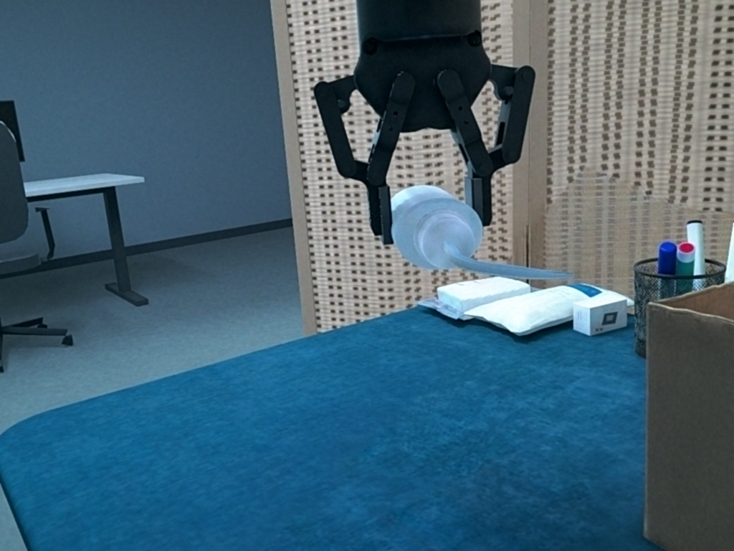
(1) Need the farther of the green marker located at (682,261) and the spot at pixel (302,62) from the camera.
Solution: The spot at pixel (302,62), by depth.
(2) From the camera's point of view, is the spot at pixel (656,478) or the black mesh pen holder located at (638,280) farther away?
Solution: The black mesh pen holder located at (638,280).
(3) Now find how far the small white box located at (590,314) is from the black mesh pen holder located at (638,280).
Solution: 97 millimeters
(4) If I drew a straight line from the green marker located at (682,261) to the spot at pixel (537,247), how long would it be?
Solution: Roughly 726 millimeters.
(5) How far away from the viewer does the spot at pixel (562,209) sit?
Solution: 1393 millimeters from the camera.
